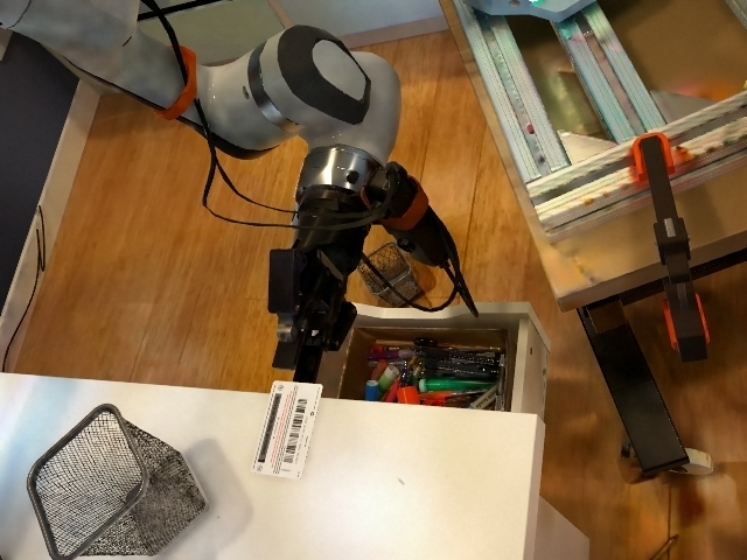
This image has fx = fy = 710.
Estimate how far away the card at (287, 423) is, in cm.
62.9
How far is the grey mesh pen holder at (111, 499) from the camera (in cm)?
62.2
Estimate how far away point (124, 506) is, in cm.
53.3
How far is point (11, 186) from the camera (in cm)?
200.9
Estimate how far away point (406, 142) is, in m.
1.71
